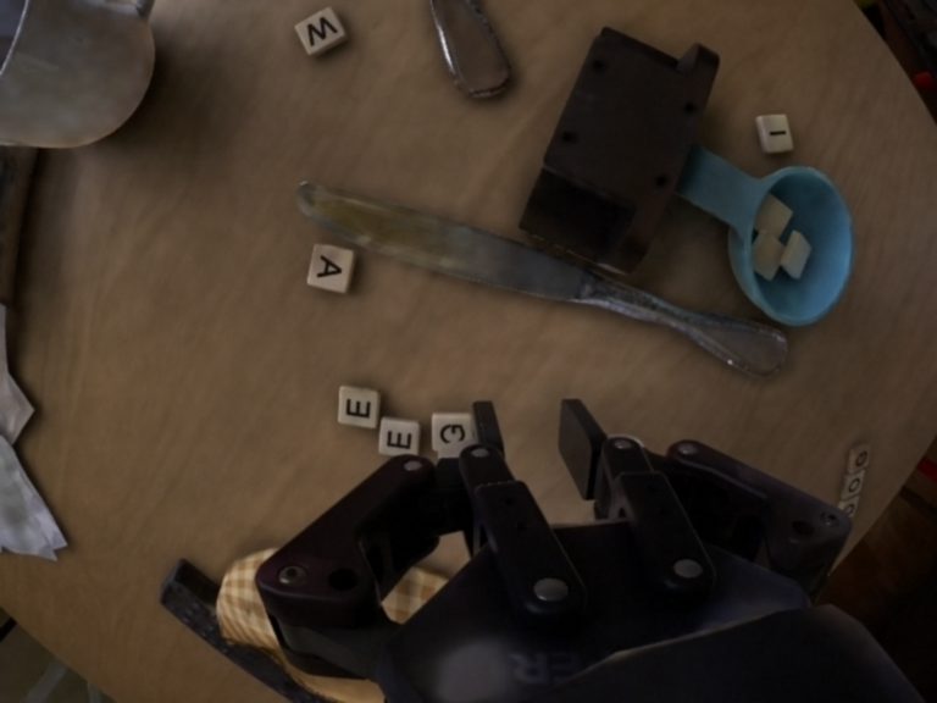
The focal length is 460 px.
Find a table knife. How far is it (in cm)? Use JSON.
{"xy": [515, 265], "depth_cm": 19.2}
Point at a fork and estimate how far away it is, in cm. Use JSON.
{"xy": [461, 44], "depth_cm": 16.4}
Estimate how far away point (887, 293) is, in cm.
19.9
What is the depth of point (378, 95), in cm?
17.4
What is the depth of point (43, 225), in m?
0.181
